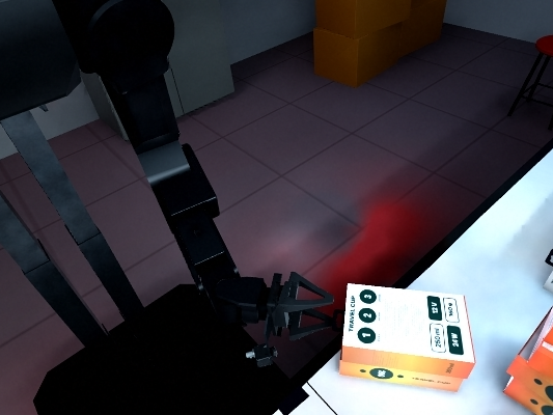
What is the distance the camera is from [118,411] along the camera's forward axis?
3.778 ft

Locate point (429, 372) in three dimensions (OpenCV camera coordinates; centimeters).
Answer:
(23.6, 25.6, 61.1)

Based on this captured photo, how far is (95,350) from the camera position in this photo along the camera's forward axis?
34.79 inches

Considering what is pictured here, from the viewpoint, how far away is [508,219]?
0.91 meters

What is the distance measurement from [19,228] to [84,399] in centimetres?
77.4

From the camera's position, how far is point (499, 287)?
2.549 ft

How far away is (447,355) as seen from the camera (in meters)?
0.58

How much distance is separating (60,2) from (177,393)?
1.06 meters

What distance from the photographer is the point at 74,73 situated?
0.47 metres

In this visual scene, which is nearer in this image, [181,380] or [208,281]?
[208,281]

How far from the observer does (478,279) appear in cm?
79.5

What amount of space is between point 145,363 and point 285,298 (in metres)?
0.84

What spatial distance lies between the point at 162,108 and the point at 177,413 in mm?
901

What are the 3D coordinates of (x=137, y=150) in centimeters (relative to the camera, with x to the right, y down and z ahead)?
(-25.4, -10.3, 73.0)

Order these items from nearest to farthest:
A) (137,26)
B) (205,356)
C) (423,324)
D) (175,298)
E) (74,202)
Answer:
1. (137,26)
2. (423,324)
3. (74,202)
4. (205,356)
5. (175,298)

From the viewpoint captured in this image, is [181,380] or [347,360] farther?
[181,380]

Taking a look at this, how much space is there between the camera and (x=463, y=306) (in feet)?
2.08
